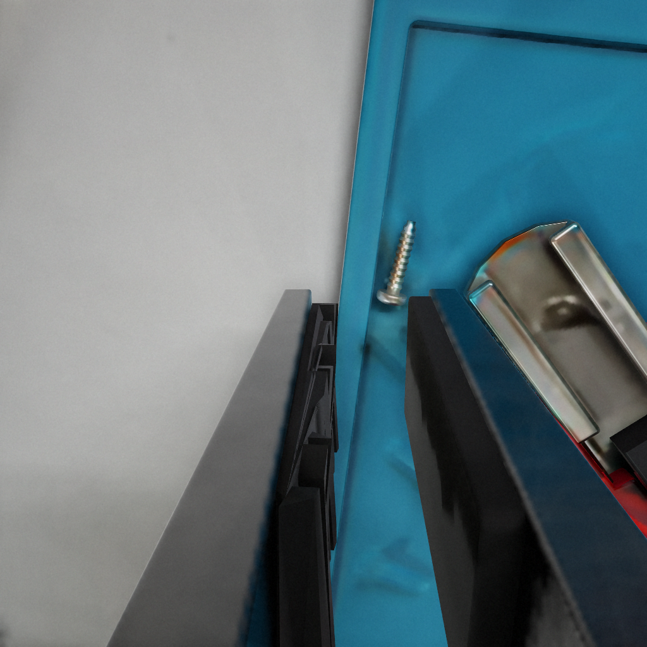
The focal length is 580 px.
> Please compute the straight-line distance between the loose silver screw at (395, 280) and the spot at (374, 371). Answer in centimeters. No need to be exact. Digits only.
2
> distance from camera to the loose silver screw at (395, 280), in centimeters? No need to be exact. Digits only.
10
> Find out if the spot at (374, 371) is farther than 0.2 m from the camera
no
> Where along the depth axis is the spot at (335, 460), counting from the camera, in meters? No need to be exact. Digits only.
0.11
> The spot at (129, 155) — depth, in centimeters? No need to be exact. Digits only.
10
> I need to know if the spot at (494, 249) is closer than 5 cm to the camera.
no
